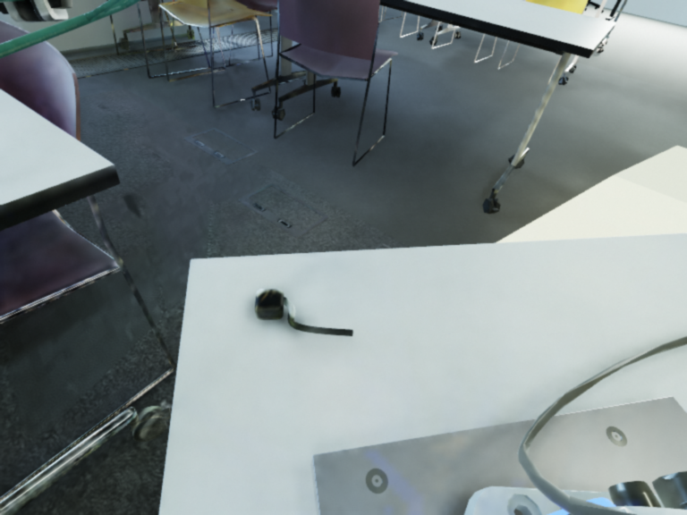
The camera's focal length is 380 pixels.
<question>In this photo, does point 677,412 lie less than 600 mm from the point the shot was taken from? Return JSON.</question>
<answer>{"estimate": true}</answer>
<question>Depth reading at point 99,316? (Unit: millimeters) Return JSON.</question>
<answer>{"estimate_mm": 1129}</answer>
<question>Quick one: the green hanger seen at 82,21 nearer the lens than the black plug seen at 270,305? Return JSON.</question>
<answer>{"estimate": false}</answer>
